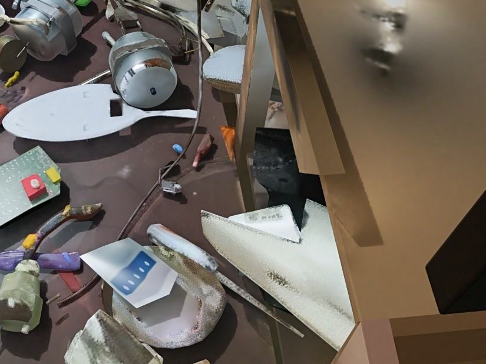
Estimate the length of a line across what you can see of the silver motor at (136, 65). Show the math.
Actual size: about 10.0 cm
Edge pixels: (124, 99), (148, 33)
Apparent size = sqrt((148 - 124)^2 + (99 - 33)^2) = 70 px
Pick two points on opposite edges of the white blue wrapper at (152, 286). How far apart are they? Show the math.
Actual size: about 15.6 cm
Edge pixels: (106, 245), (207, 335)
Apparent size = sqrt((207 - 106)^2 + (335 - 245)^2) = 135 px
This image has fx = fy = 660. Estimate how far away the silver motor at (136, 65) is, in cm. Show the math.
Depth = focal length * actual size / apparent size = 660 * 10.0 / 70 = 94.3 cm
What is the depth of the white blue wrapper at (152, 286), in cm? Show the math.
Depth = focal length * actual size / apparent size = 660 * 15.6 / 135 = 76.3 cm
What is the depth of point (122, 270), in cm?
75.2
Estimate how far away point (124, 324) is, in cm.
74.1
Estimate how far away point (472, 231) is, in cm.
32.1
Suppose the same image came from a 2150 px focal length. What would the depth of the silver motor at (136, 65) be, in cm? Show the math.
Depth = focal length * actual size / apparent size = 2150 * 10.0 / 70 = 307.1 cm
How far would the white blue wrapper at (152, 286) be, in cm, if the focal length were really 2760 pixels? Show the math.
Depth = focal length * actual size / apparent size = 2760 * 15.6 / 135 = 318.9 cm
